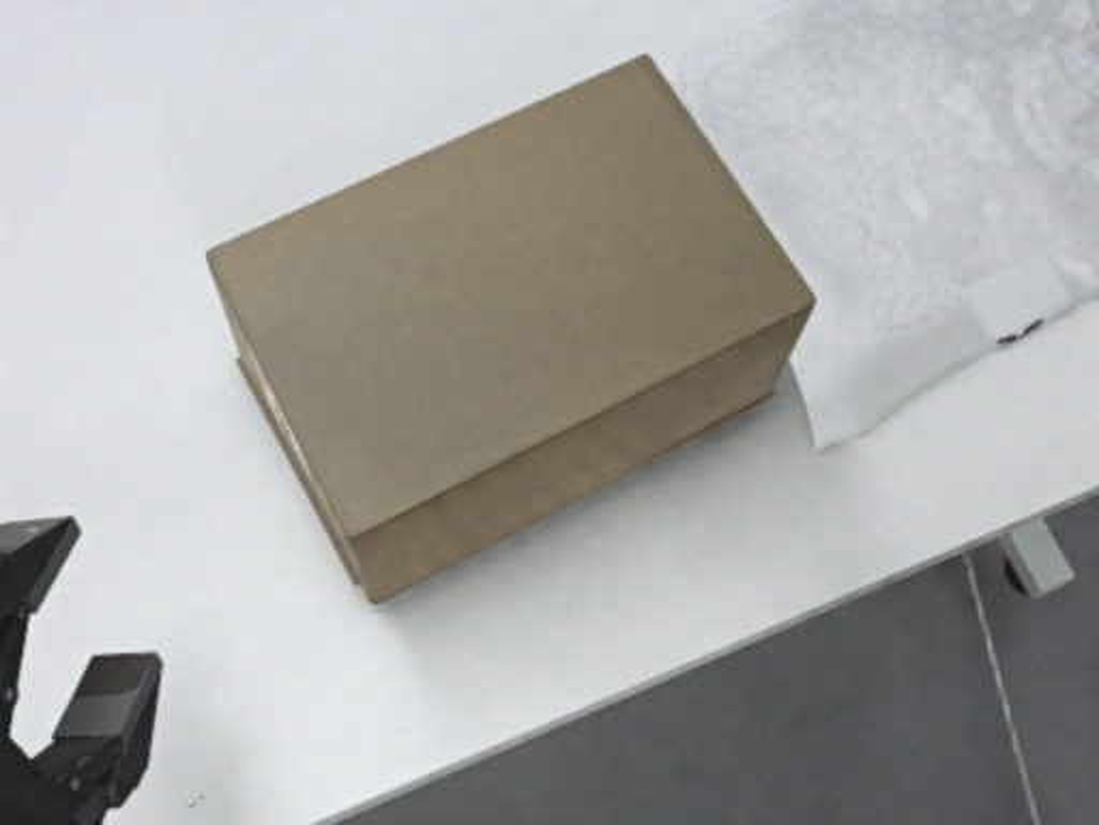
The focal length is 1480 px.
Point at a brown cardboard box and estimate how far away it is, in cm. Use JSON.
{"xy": [365, 349], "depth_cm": 60.1}
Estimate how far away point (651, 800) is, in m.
1.429
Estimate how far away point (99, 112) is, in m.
0.768
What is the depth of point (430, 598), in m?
0.677
